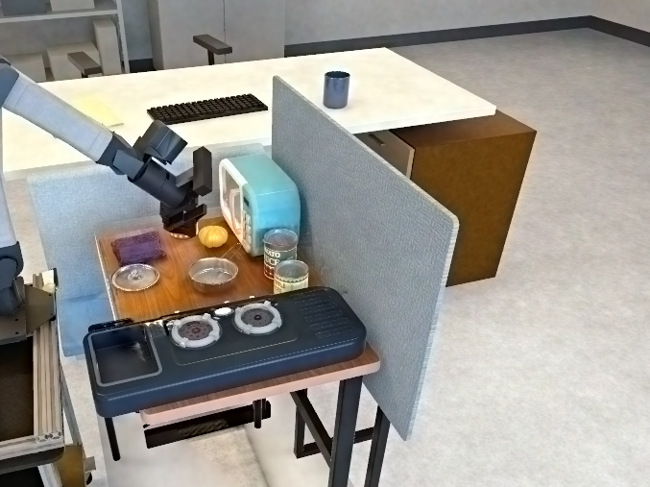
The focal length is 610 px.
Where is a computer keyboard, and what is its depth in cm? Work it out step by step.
Position in the image: (239, 105)
Endpoints: (150, 117), (261, 101)
Span in the image = sqrt((261 - 150)^2 + (117 - 101)^2) = 112 px
True span: about 35.5 cm
Depth = focal length * true span / span in the image = 610 * 35.5 / 112 = 193.3 cm
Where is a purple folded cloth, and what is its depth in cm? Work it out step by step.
Position in the image: (136, 253)
Endpoints: (114, 254), (160, 244)
Span in the image = sqrt((160 - 114)^2 + (254 - 244)^2) = 47 px
True span: about 10.0 cm
Depth = focal length * true span / span in the image = 610 * 10.0 / 47 = 129.8 cm
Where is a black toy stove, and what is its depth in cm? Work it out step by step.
Position in the image: (227, 361)
Endpoints: (88, 374), (355, 312)
Span in the image = sqrt((355 - 88)^2 + (374 - 312)^2) = 274 px
True span: about 46.5 cm
Depth = focal length * true span / span in the image = 610 * 46.5 / 274 = 103.5 cm
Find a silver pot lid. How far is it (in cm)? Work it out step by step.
Position in the image: (127, 279)
Endpoints: (110, 277), (159, 277)
Span in the image = 159 - 110 = 49 px
True span: about 9.9 cm
Depth = focal length * true span / span in the image = 610 * 9.9 / 49 = 123.2 cm
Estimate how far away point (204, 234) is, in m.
1.32
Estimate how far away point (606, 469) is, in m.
1.72
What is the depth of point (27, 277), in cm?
251.3
